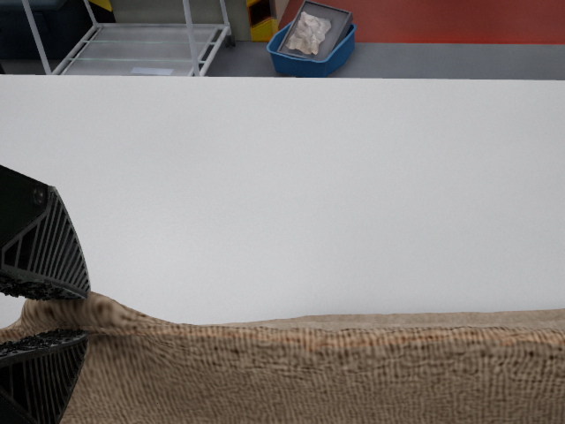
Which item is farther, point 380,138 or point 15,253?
point 380,138

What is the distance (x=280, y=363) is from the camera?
197mm

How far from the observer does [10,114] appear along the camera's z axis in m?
0.488

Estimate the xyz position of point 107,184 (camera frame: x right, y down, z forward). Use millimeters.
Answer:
(-124, -20, 411)

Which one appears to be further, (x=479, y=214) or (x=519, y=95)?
(x=519, y=95)

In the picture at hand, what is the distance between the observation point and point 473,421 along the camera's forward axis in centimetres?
20.7

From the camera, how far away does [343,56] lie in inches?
78.15

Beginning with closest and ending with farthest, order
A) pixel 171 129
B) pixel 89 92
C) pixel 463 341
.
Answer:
pixel 463 341 → pixel 171 129 → pixel 89 92

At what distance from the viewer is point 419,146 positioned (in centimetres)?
40.6

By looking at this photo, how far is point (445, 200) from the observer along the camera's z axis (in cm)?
36.6

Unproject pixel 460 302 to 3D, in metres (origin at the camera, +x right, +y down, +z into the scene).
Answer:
(0.096, 0.049, 0.311)

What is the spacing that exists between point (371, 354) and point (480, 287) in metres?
0.148

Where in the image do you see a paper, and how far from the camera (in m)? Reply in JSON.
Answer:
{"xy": [305, 30], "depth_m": 1.992}

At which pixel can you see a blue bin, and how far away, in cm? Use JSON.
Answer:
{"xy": [343, 54], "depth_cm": 198.2}

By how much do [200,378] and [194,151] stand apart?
0.246 metres

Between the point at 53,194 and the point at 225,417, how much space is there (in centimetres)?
11.0

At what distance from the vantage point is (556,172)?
0.374 meters

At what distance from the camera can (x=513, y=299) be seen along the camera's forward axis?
12.18 inches

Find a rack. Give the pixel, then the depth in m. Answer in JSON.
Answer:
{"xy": [111, 56], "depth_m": 2.031}

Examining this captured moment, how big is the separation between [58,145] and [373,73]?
1.625 metres
